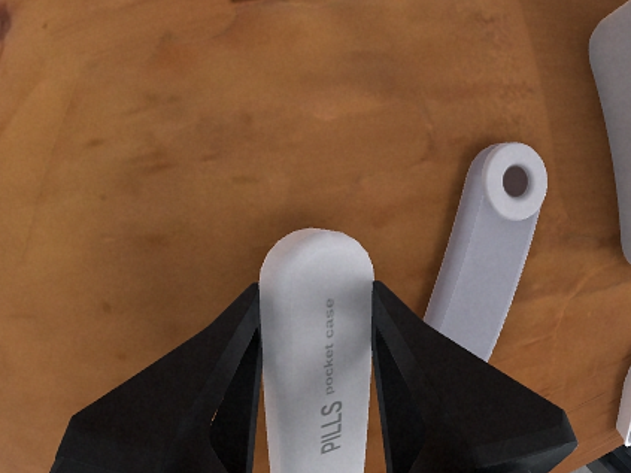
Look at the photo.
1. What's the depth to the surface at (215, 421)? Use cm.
9.0 centimeters
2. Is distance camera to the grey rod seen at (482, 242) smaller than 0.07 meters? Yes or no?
No
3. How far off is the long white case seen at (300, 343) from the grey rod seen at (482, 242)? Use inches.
3.1 inches
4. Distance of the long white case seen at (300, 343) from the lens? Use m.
0.101 meters
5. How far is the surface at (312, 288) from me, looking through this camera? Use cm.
10.1 centimeters
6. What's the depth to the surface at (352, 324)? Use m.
0.109 meters
